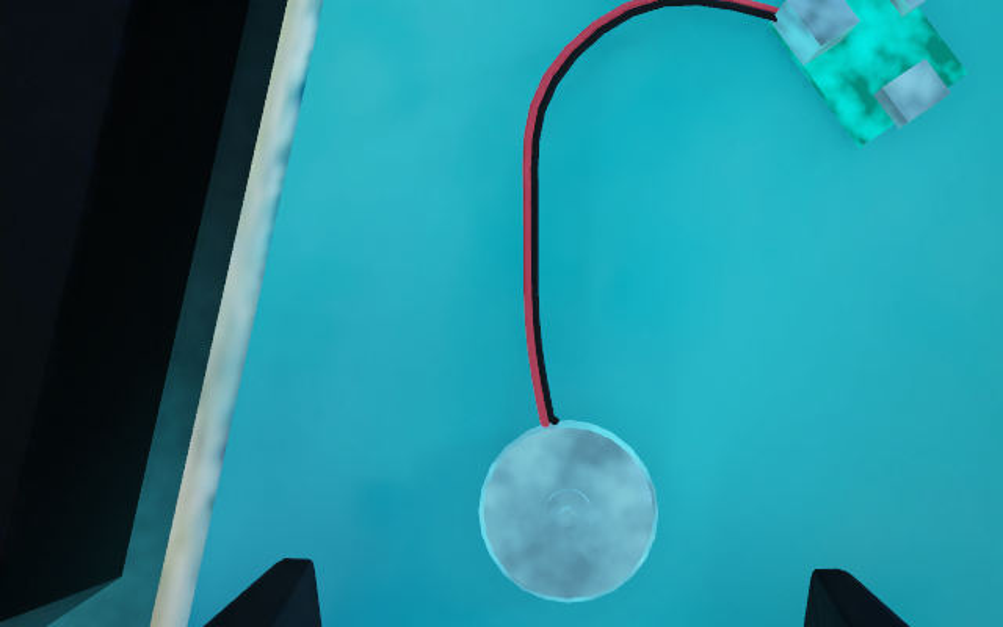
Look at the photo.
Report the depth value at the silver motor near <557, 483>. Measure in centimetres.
The depth is 16 centimetres.
